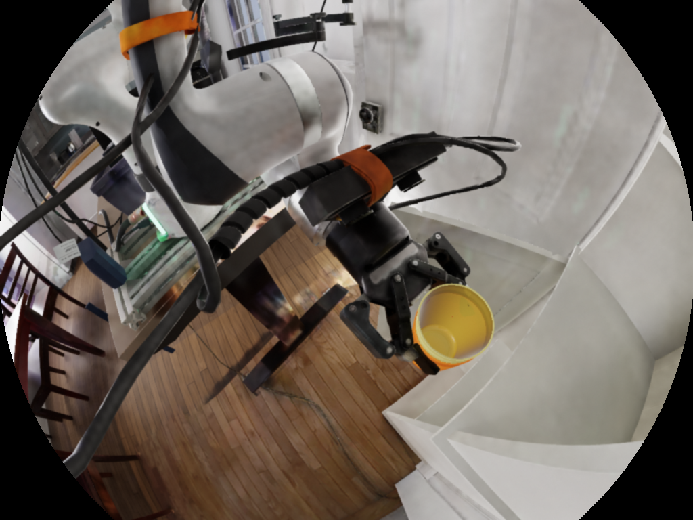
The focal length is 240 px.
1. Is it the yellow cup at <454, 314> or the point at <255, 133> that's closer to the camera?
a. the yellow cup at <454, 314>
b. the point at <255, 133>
b
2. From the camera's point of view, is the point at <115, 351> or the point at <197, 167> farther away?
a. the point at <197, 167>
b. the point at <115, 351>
b
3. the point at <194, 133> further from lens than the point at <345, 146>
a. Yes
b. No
b
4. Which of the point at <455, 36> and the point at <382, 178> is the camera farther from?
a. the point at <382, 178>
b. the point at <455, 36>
b
